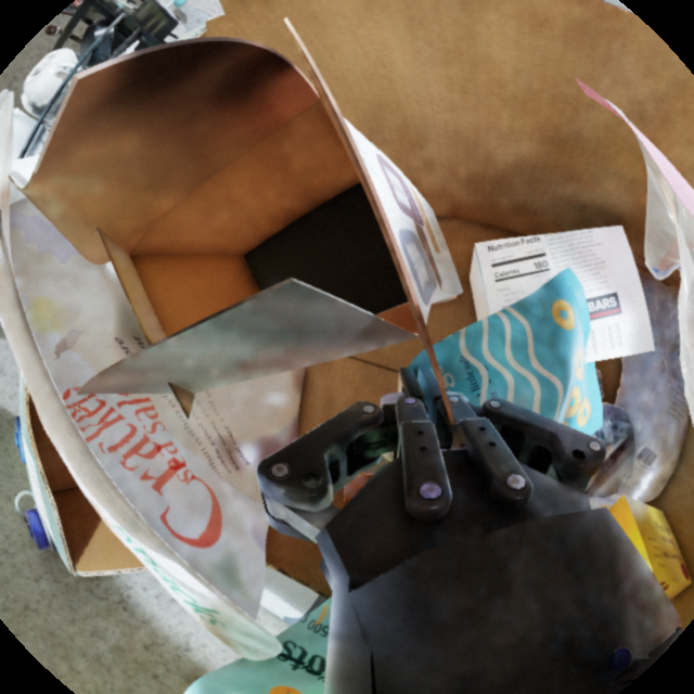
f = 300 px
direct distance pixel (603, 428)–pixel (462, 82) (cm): 31.3
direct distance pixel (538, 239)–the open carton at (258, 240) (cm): 22.4
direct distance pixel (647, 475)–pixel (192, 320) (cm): 45.3
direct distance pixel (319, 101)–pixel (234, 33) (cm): 14.3
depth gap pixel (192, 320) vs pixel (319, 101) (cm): 9.8
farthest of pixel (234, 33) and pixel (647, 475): pixel (647, 475)
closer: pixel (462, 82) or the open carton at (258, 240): pixel (462, 82)
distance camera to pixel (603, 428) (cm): 21.4
